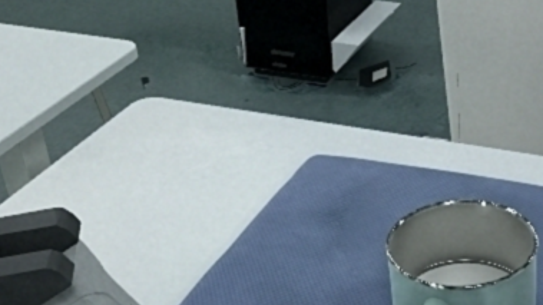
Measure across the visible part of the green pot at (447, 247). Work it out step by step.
Physical span ≈ 17.4 cm
Edges: (392, 299), (537, 248)
Apparent span = √((537 - 392)² + (299 - 248)²) = 154 px
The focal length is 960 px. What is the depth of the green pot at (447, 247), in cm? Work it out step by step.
Depth = focal length · physical span / apparent span = 960 · 17.4 / 154 = 108.5 cm
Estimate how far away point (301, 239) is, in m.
1.248
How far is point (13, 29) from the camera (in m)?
1.928
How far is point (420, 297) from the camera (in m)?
1.033
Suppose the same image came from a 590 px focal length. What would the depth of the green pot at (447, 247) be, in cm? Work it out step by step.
Depth = focal length · physical span / apparent span = 590 · 17.4 / 154 = 66.7 cm
